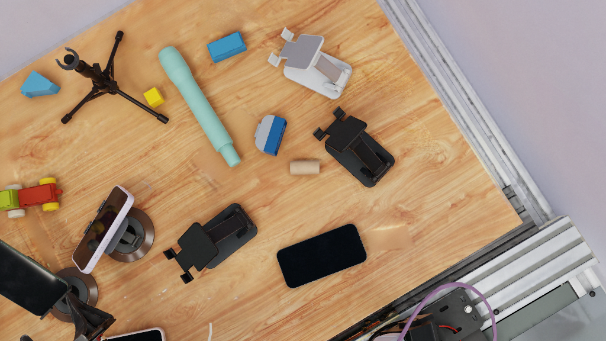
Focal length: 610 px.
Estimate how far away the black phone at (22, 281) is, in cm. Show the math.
Physical size ≈ 7.4 cm
Edge pixels: (10, 300), (35, 262)
Apparent size = √((35 − 10)² + (300 − 262)²) = 45 px
Distance from the camera = focal length × physical size ÷ apparent size = 610 × 7.4 ÷ 45 = 100.3 cm
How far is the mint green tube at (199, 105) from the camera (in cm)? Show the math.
Physical size ≈ 24.5 cm
Edge pixels: (163, 48), (236, 165)
Apparent size = √((236 − 163)² + (165 − 48)²) = 138 px
Distance from the camera = focal length × physical size ÷ apparent size = 610 × 24.5 ÷ 138 = 108.3 cm
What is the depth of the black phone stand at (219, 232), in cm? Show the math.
Physical size ≈ 14.1 cm
Edge pixels: (178, 264), (246, 213)
Apparent size = √((246 − 178)² + (264 − 213)²) = 85 px
Distance from the camera = focal length × physical size ÷ apparent size = 610 × 14.1 ÷ 85 = 101.2 cm
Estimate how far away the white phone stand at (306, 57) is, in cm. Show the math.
Physical size ≈ 12.6 cm
Edge pixels: (283, 46), (348, 79)
Apparent size = √((348 − 283)² + (79 − 46)²) = 73 px
Distance from the camera = focal length × physical size ÷ apparent size = 610 × 12.6 ÷ 73 = 105.3 cm
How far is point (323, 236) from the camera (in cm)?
103.4
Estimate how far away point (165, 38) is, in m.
1.115
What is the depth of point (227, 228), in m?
1.009
